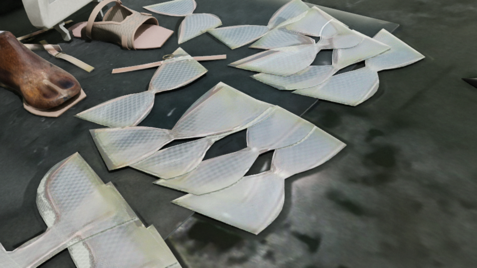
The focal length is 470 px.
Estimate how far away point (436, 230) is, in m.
0.47
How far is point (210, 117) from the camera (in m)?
0.67
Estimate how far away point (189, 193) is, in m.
0.56
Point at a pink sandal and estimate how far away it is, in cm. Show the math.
Position in the image: (119, 21)
Opposite edges: (89, 16), (170, 36)
Apparent span = √((170 − 89)² + (36 − 16)²) = 83 px
Physical span ≈ 15.6 cm
Distance from the camera = focal length × physical span ÷ apparent span = 470 × 15.6 ÷ 83 = 88.3 cm
